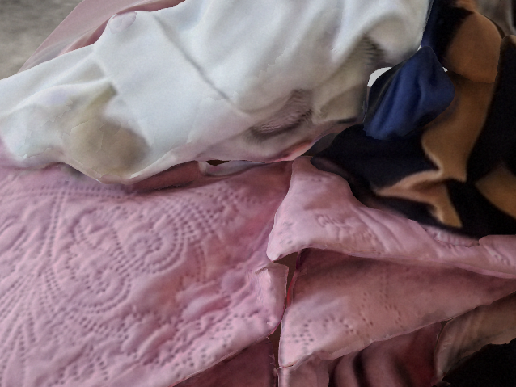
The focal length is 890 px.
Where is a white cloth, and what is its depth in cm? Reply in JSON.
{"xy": [294, 59], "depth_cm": 44.8}
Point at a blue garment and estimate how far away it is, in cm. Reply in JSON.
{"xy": [427, 97], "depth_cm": 43.1}
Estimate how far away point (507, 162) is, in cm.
45.6
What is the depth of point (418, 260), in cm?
43.0
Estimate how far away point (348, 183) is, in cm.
46.8
